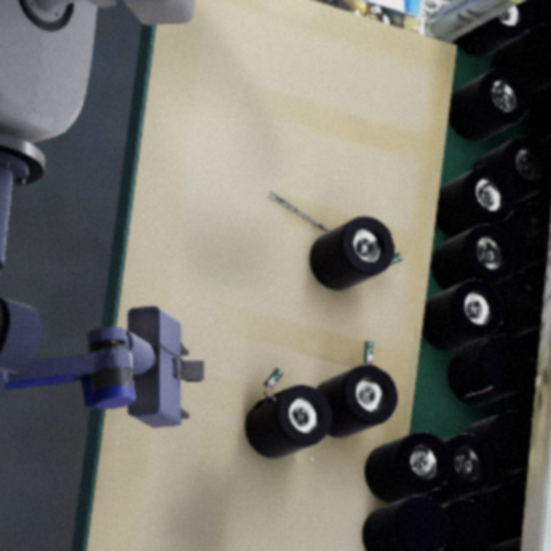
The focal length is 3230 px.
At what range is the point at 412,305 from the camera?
4790mm

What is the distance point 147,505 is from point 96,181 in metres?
1.082

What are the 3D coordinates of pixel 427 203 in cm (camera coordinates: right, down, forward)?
(22.7, -10.8, 484.6)

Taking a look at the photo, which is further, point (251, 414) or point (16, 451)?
point (16, 451)

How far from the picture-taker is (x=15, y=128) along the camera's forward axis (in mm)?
3869

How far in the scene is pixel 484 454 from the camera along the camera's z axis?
4.696m

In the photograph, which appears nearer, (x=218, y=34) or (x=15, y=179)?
(x=15, y=179)

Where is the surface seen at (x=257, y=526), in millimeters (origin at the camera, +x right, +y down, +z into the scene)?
(-25, 355, 4578)

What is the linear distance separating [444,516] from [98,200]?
111.6cm

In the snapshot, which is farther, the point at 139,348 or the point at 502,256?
the point at 502,256

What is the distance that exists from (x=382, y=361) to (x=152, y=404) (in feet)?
1.722

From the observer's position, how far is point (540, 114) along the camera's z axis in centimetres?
500.6

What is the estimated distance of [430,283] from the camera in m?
4.850

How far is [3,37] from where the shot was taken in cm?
384.4

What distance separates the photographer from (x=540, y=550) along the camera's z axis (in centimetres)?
433.1

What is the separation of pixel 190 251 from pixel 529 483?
611mm

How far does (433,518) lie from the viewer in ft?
15.071

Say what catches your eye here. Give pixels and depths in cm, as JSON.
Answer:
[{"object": "black cylinder", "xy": [404, 527], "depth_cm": 456.7}]
